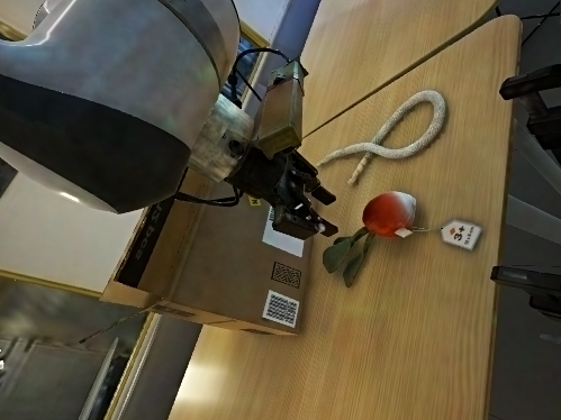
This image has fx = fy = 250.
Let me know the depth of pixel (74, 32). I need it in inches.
5.2
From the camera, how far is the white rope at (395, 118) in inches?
19.9
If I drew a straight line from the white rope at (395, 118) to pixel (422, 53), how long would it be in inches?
6.6
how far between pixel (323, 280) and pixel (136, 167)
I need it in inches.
16.7
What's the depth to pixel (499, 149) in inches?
12.6
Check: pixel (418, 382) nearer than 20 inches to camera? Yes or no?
yes
